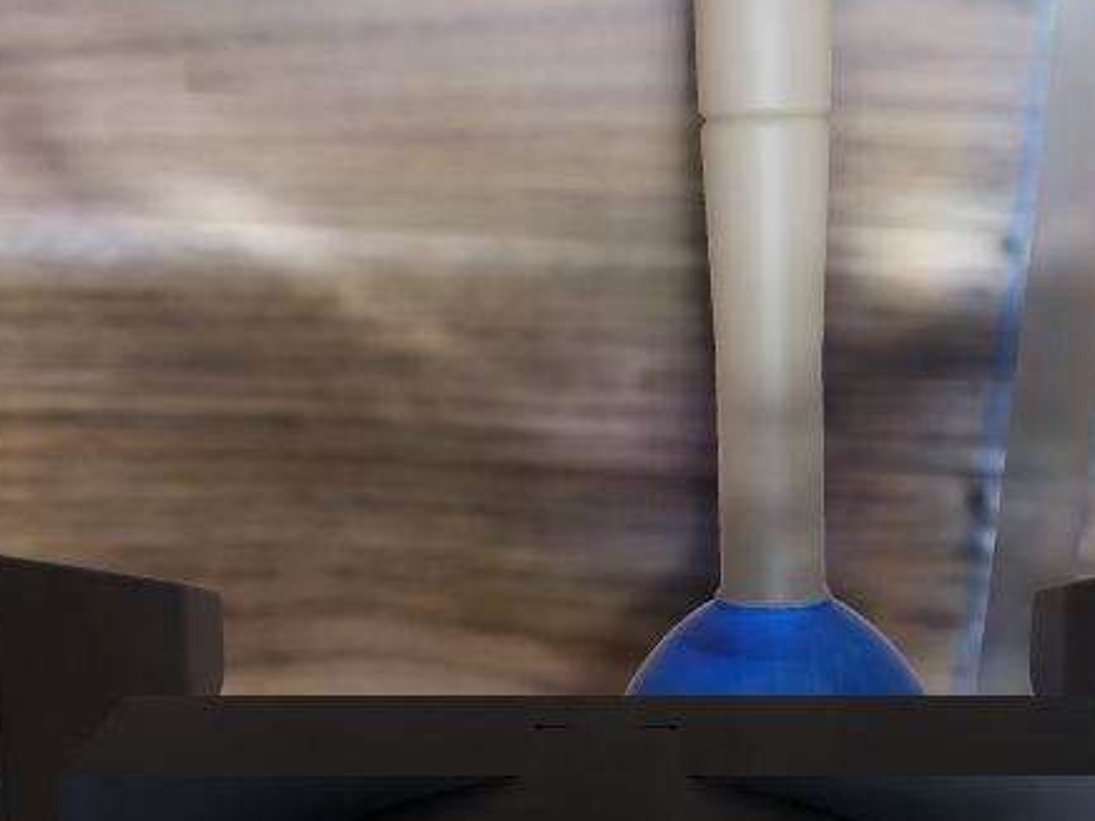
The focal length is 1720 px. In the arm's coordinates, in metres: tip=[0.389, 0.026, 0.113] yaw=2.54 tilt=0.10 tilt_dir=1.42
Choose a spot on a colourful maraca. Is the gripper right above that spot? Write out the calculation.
Colourful maraca: at (764, 59)
Going straight down, the gripper lands at: (608, 397)
Gap right in the picture ~ 0.022 m
Gap up in the picture ~ 0.055 m
Picture right, in the arm's axes = (cos(yaw), sin(yaw)) = (cos(2.54), sin(2.54)) = (-0.824, 0.566)
Picture up, in the arm's axes = (-sin(yaw), cos(yaw)) = (-0.566, -0.824)
Move = gap right * picture right + gap up * picture up = 0.022 * (-0.824, 0.566) + 0.055 * (-0.566, -0.824) = (-0.049, -0.033) m
Target = tip + move = (0.389, 0.026) + (-0.049, -0.033) = (0.340, -0.007) m
Distance to move = sqrt((-0.049)**2 + (-0.033)**2) = 0.059 m
Lined up (within 0.02 m)? 0.059 >= 0.02, so no
